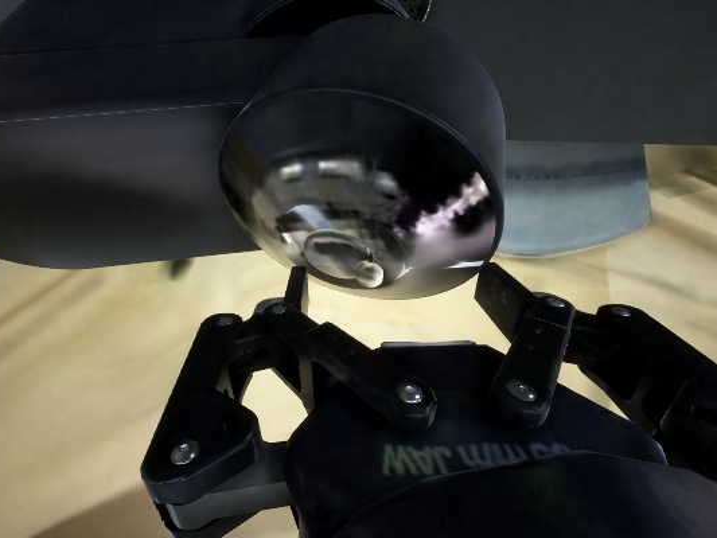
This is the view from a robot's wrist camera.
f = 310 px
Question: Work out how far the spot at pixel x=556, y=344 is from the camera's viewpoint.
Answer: 0.092 m or so.

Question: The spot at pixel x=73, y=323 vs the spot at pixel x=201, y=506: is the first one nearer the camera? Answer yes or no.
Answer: No

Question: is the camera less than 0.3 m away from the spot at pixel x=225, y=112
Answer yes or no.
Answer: Yes

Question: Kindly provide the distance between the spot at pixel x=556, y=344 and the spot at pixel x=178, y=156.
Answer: Looks like 0.165 m.

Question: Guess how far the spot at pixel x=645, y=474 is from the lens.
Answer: Close to 0.040 m.

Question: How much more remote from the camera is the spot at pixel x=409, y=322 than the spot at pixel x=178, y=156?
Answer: Roughly 0.332 m.

